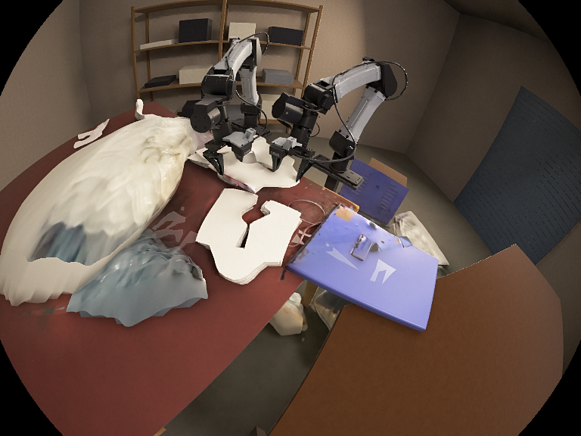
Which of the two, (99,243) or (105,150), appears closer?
(99,243)

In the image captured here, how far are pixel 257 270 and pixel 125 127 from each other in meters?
0.569

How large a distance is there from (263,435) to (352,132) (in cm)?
135.2

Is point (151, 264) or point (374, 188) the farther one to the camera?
point (374, 188)

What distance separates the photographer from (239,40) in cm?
49.9

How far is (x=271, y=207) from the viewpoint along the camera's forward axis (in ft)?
1.891

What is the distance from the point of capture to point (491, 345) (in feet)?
1.266

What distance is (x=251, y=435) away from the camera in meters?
0.655

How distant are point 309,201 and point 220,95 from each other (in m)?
0.406

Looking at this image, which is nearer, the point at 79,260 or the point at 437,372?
the point at 79,260

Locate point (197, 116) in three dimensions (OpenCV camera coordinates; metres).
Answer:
(-0.214, -0.235, 0.431)

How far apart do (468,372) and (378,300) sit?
0.378 metres

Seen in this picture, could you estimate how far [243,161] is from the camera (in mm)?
680

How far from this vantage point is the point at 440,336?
0.417 meters

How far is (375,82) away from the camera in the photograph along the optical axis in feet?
1.838

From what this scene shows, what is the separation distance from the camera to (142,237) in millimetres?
472

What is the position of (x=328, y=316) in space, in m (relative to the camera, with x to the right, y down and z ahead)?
(0.218, 0.563, 1.139)
